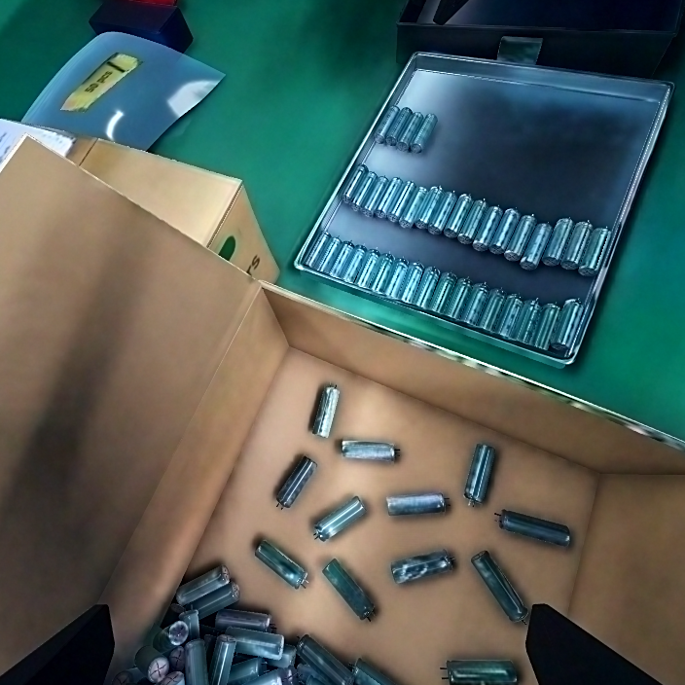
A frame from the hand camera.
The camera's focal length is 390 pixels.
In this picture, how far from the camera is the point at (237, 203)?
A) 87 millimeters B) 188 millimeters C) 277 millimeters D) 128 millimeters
C
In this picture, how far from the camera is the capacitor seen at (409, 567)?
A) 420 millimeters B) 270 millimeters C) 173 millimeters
B
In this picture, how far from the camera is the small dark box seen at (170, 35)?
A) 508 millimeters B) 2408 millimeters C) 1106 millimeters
A
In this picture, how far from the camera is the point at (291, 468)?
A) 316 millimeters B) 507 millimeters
A
